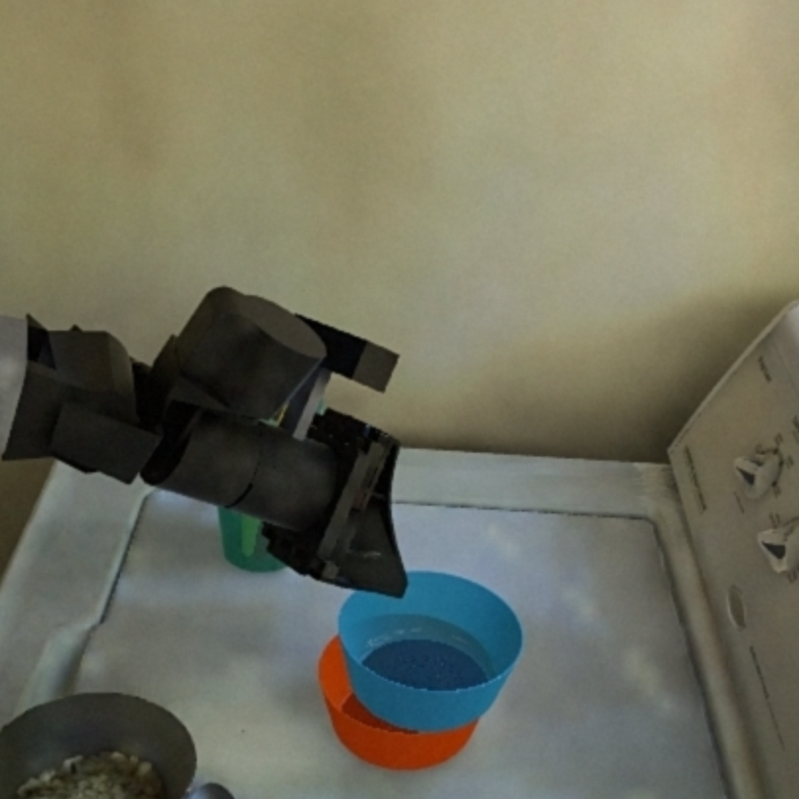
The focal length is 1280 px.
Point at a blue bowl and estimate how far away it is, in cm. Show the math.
Location: (418, 685)
Edges: (342, 651), (521, 651)
Apparent span = 521 - 342 = 179 px
True span: about 11.7 cm
Depth = focal length * true span / apparent span = 1280 * 11.7 / 179 = 83.7 cm
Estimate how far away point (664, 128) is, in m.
1.098
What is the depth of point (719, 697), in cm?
93.8
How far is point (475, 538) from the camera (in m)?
1.079
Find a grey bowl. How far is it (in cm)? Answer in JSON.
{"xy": [36, 733], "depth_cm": 78.0}
